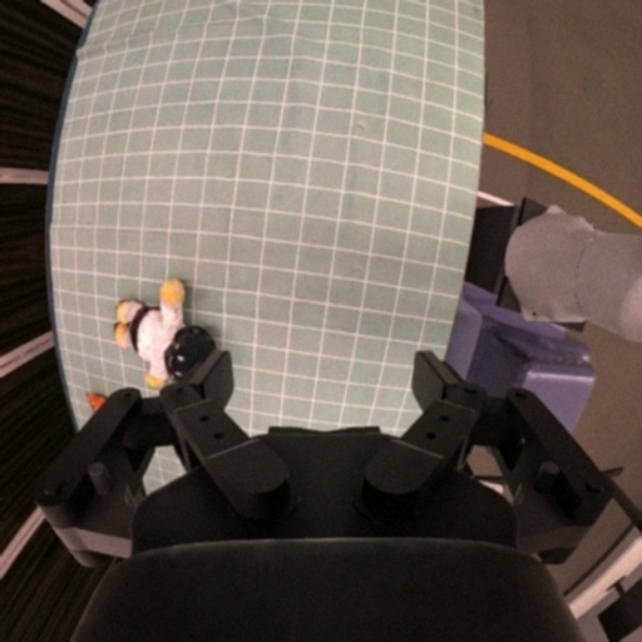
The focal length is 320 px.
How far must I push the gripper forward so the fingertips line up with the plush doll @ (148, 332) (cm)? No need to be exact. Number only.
24
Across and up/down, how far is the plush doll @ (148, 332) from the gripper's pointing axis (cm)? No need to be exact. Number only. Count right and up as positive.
-24, -6
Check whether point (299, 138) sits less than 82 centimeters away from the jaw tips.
yes
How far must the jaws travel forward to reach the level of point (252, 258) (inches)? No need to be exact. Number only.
11
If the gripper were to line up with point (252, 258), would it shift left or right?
left
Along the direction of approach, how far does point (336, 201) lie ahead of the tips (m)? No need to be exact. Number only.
0.28
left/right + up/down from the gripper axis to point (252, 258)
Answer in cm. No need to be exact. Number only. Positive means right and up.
-9, 3
